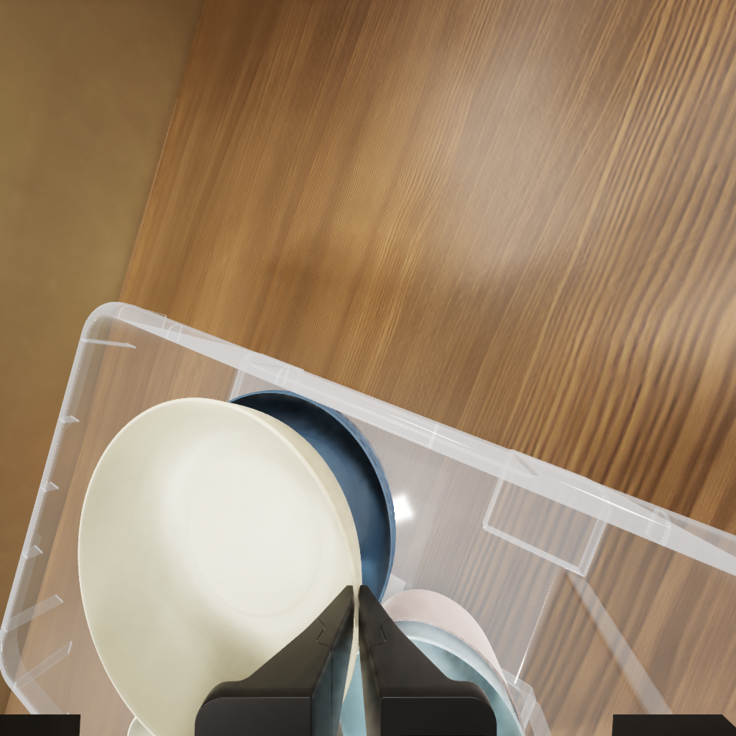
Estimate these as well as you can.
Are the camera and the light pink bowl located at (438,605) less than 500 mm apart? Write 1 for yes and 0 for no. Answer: 1
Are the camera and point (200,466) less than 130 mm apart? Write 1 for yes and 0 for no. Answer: 0
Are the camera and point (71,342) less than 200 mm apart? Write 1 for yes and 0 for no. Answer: 0
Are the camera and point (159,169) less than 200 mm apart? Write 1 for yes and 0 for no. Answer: 0
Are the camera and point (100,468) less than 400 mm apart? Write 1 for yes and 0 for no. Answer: 1
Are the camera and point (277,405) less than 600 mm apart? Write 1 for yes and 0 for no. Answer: 1
